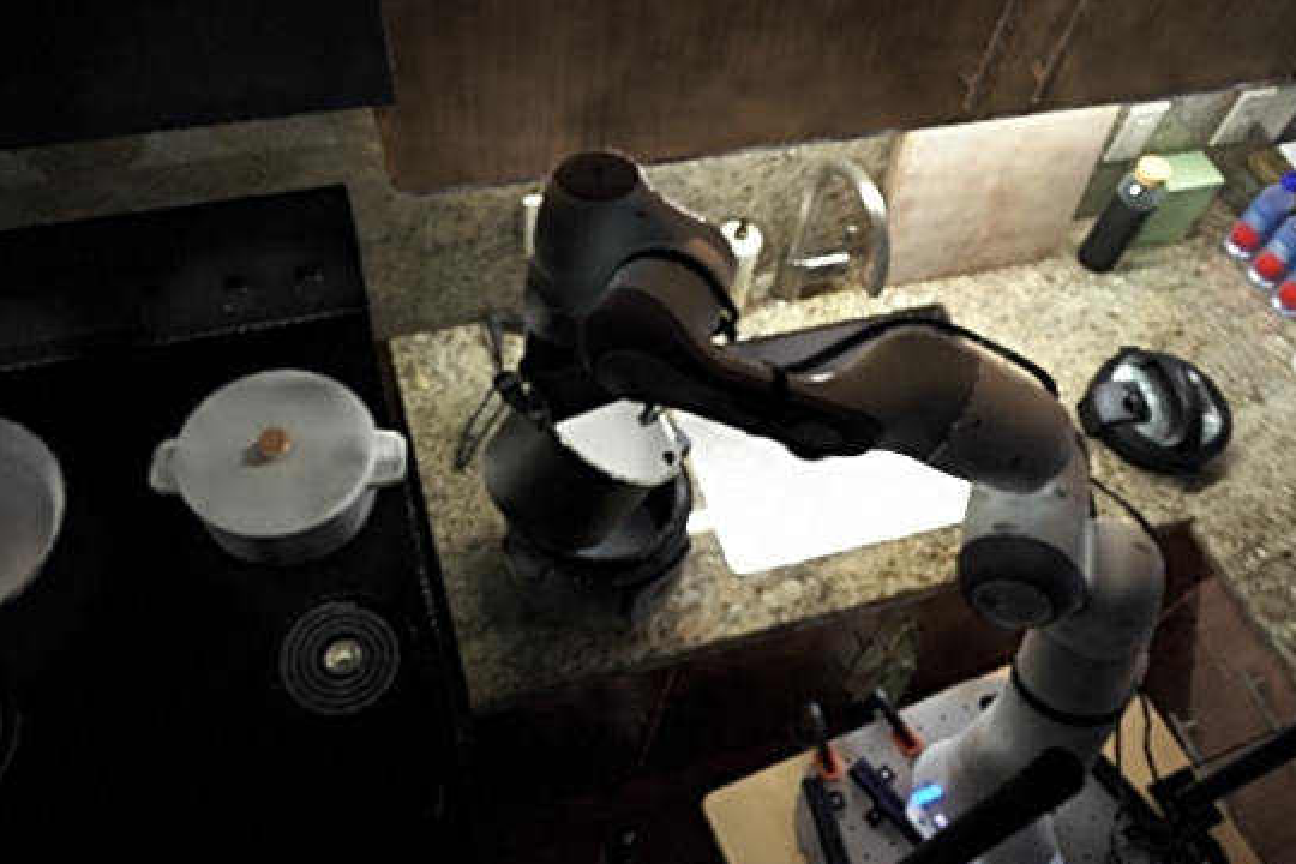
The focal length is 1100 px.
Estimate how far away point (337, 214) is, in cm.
139.0
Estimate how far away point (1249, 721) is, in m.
1.701
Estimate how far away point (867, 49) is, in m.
1.111
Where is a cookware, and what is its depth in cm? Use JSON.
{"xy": [303, 459], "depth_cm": 137.2}
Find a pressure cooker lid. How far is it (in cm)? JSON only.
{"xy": [1165, 435], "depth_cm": 170.9}
